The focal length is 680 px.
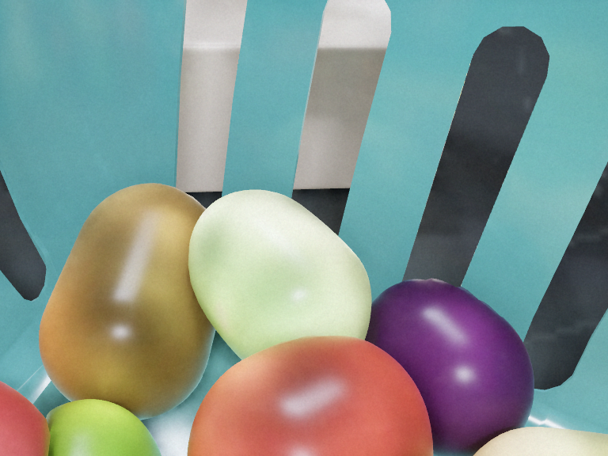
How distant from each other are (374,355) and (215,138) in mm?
98

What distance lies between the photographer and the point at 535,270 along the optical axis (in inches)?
5.96

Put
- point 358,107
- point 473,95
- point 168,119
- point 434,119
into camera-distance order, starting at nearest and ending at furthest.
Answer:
point 434,119 → point 168,119 → point 358,107 → point 473,95

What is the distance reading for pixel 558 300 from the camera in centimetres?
19.8

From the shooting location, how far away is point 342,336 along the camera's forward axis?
0.419ft

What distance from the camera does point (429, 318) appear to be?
0.141 metres

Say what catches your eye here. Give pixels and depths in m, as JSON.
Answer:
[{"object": "pale green toy produce", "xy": [261, 292], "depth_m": 0.131}]

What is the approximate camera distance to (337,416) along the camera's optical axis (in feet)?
0.366

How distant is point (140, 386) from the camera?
0.453ft

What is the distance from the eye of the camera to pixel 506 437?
128mm

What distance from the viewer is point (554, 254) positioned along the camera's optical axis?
0.147 metres

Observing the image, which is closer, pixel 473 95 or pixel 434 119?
pixel 434 119

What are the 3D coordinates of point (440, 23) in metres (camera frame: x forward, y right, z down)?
(0.129, 0.026, -0.039)

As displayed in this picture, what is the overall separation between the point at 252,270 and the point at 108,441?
0.134 feet

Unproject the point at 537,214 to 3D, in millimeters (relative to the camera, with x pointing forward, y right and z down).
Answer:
(144, 50, -3)

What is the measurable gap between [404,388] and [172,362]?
0.049 meters

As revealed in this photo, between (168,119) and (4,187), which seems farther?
(4,187)

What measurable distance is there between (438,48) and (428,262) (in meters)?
0.086
